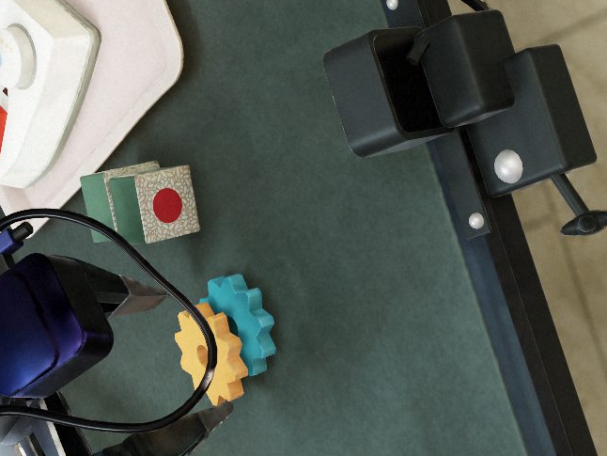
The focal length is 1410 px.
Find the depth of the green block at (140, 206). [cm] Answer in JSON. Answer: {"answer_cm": 71.2}
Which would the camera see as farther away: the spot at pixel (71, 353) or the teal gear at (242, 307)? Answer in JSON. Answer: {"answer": "teal gear at (242, 307)"}
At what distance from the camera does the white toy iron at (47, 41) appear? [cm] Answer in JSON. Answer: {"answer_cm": 75.8}
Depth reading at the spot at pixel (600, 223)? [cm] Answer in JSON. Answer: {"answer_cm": 56.0}
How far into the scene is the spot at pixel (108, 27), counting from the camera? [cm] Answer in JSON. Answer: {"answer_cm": 75.8}
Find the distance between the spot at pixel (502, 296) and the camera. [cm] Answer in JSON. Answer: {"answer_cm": 59.3}
